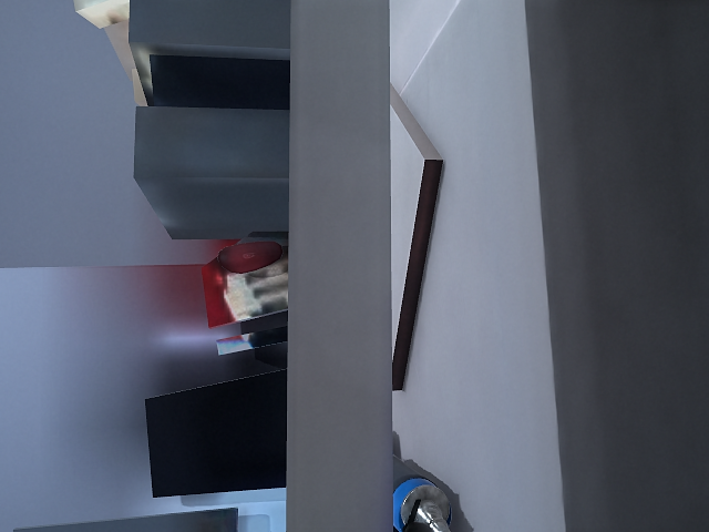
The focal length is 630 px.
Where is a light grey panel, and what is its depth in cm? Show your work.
Location: (338, 156)
Endpoints: (288, 265), (391, 265)
Span in pixels = 391 - 288 = 103 px
Real span: about 1.2 cm
Depth = focal length * real span / span in pixels = 630 * 1.2 / 103 = 7.3 cm
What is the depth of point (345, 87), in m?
0.077
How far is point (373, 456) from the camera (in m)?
0.072
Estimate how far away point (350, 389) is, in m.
0.073
